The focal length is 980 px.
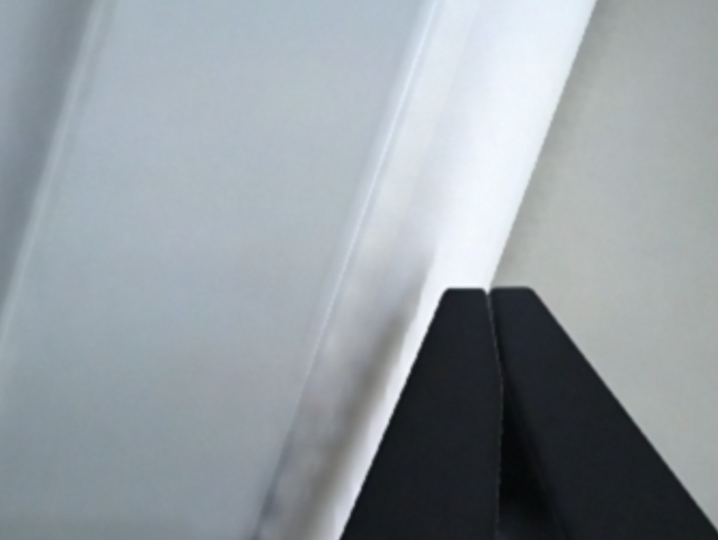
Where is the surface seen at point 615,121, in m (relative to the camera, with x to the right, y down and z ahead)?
(0.074, -0.043, 0.281)

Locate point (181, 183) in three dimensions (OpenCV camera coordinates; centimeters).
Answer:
(-1.1, -0.5, 6.0)

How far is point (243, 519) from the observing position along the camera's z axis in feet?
0.200

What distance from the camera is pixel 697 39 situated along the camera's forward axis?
0.275m

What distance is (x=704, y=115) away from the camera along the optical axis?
27.7cm

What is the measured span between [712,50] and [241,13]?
0.245 meters

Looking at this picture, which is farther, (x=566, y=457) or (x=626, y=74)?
(x=626, y=74)

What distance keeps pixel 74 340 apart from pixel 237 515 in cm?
1.5

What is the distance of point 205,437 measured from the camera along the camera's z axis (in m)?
0.061

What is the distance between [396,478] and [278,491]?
1.2cm

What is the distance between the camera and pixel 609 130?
282 millimetres

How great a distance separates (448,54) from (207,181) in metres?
0.018

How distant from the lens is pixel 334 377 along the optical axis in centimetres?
6.8

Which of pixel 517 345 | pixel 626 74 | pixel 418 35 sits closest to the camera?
pixel 418 35

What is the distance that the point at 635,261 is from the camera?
0.930 ft

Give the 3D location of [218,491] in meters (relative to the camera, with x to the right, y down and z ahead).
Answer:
(-0.009, 0.014, 0.061)

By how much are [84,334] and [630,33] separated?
9.72 inches

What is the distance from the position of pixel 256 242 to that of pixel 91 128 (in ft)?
0.041

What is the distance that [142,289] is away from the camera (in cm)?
6.1

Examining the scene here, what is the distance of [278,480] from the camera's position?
0.061m

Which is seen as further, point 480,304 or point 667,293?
point 667,293

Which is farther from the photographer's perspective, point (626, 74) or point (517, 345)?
point (626, 74)

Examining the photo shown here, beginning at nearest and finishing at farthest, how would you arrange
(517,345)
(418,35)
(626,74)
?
(418,35) < (517,345) < (626,74)
